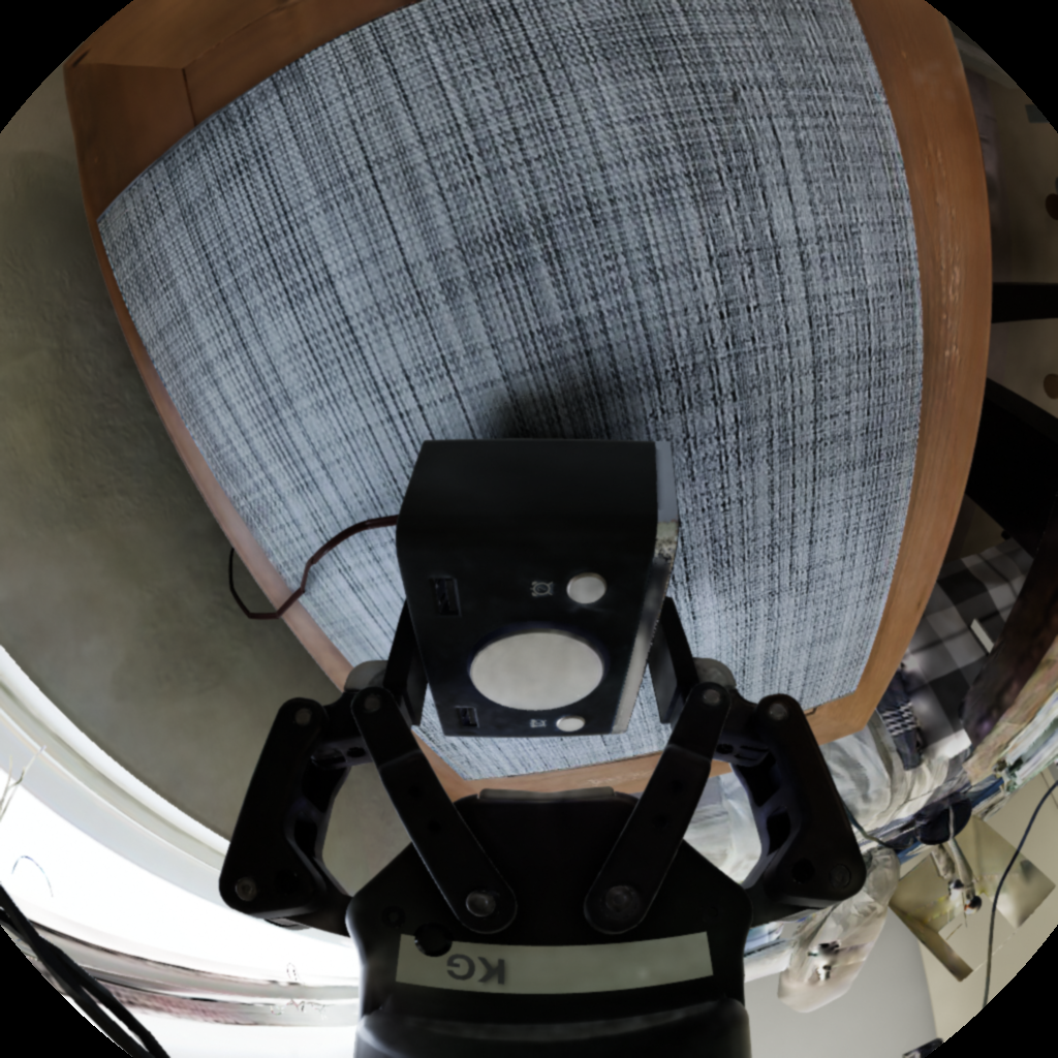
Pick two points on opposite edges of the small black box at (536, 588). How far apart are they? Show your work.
Physical size: about 6.8 cm
Edge pixels: (404, 588), (667, 588)
Apparent size = 667 - 404 = 263 px
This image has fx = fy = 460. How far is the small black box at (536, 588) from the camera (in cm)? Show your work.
Distance from the camera = focal length * physical size / apparent size = 460 * 6.8 / 263 = 11.9 cm
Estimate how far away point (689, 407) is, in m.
0.165
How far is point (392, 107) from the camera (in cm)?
10.2
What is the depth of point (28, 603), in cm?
12.4
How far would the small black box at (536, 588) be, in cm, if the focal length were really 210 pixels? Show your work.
Distance from the camera = focal length * physical size / apparent size = 210 * 6.8 / 263 = 5.4 cm
